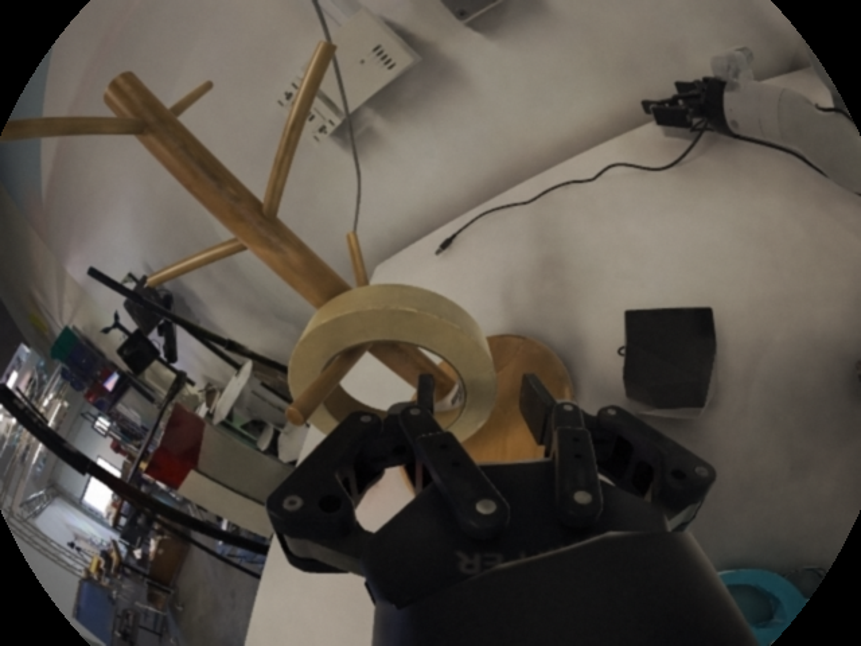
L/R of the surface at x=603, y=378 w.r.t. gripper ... right
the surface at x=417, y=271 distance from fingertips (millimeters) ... 386
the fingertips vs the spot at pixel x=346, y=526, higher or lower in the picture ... higher
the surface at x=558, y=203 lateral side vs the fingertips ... right
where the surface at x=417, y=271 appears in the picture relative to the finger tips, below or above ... above
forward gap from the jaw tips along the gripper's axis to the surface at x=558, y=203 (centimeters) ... 25.8
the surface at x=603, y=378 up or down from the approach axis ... down
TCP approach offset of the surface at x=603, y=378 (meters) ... 0.036
